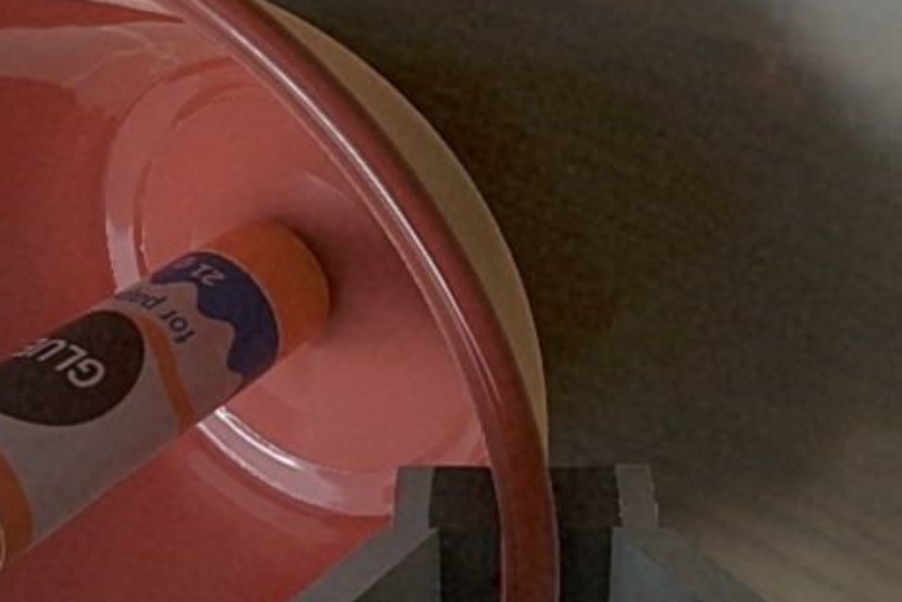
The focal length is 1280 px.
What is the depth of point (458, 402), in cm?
23.2
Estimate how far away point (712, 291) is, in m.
0.218
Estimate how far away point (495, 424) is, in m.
0.156
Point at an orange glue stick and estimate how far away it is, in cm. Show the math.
Pixel: (150, 364)
Opposite edges: (78, 315), (172, 442)
Apparent size = √((172 − 78)² + (442 − 315)²) = 158 px
True size ≈ 2.5 cm
Depth = focal length × true size / apparent size = 1280 × 2.5 / 158 = 20.3 cm
